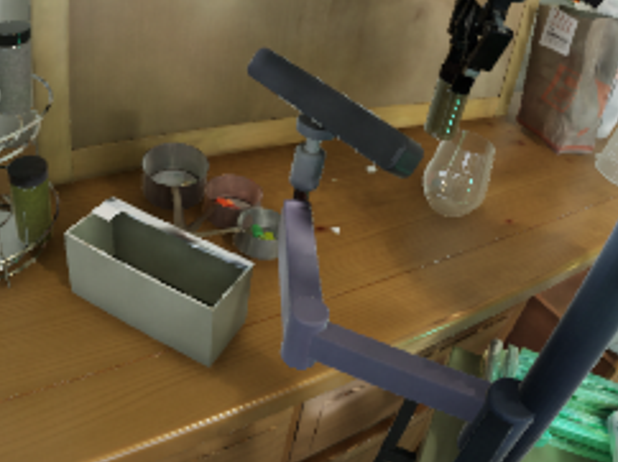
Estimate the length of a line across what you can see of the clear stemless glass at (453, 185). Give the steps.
Physical span ≈ 12.5 cm
Edge pixels: (439, 214), (479, 135)
Span in pixels = √((479 − 439)² + (214 − 135)²) = 89 px
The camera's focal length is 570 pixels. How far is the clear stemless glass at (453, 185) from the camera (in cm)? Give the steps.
Distance from the camera = focal length × physical span / span in pixels = 570 × 12.5 / 89 = 80.1 cm
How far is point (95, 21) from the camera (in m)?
0.558
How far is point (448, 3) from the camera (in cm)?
90.6
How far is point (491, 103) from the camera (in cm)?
112.8
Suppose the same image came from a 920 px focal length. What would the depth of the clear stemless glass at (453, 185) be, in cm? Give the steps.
Distance from the camera = focal length × physical span / span in pixels = 920 × 12.5 / 89 = 129.2 cm
